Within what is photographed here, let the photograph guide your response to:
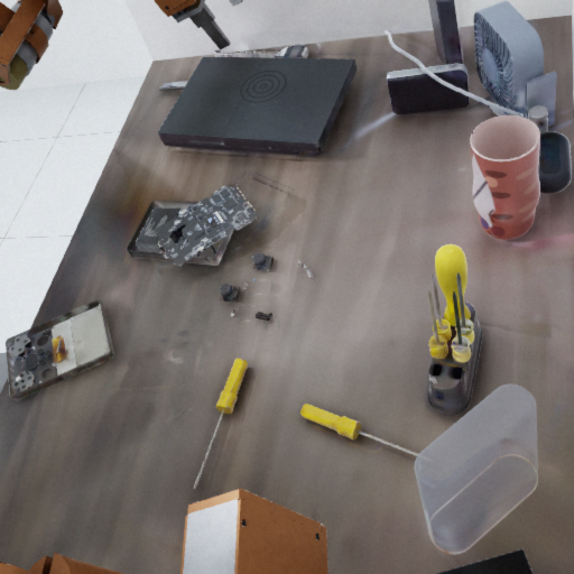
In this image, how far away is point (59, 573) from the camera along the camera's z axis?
0.302m

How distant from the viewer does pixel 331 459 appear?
0.641 m

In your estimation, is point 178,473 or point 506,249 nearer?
point 178,473

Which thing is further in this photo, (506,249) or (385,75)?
(385,75)

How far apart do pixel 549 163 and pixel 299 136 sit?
300mm

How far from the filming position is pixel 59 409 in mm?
755

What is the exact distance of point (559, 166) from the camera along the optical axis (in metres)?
0.723

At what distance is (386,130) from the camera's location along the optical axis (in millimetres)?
886

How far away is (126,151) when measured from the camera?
1.000 metres

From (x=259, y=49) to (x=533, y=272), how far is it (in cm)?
57.8

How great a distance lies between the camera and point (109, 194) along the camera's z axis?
95.2 centimetres

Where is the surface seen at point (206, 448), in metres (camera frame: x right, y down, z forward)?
(-0.078, 0.157, 0.681)

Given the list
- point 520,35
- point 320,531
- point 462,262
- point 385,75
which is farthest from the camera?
point 385,75

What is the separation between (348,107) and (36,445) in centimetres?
56.6

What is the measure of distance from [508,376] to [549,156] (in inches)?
9.70

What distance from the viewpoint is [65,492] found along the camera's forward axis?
2.271 ft

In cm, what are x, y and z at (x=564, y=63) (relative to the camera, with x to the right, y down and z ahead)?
(34.5, -27.8, 87.6)

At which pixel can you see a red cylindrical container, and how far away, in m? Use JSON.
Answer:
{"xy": [517, 161], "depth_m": 0.636}

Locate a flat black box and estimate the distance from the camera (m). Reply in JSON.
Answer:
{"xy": [233, 119], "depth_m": 0.926}

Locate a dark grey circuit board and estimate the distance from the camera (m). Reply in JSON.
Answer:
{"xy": [198, 219], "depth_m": 0.837}
